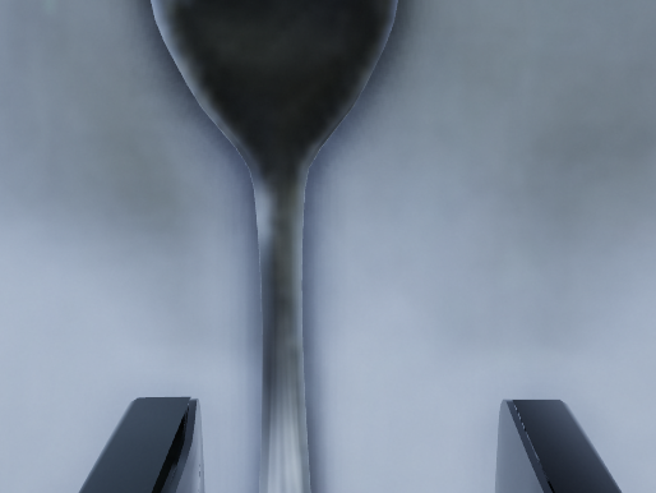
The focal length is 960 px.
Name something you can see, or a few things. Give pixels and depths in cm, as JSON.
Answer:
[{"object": "metal utensil", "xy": [253, 38], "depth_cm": 10.8}]

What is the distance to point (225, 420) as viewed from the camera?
5.05 inches

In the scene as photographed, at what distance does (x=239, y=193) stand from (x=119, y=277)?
19mm

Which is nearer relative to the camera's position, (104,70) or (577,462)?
(577,462)

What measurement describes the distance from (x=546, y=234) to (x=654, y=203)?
14mm

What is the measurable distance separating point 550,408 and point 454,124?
0.136ft

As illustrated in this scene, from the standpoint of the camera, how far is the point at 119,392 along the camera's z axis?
0.128 m

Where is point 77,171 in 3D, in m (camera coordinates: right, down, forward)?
(-0.031, -0.009, 0.120)

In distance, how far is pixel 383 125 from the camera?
0.119 metres

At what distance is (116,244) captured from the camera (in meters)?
0.123

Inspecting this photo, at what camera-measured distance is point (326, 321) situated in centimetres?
12.5

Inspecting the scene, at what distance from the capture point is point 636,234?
12.2 centimetres

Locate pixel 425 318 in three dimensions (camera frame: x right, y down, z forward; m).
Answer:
(0.013, 0.009, 0.125)

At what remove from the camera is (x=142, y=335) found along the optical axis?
12.6 cm

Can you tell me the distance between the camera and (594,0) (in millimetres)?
115

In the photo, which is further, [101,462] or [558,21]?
[558,21]

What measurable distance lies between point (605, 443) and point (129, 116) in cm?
7.6

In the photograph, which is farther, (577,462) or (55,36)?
(55,36)
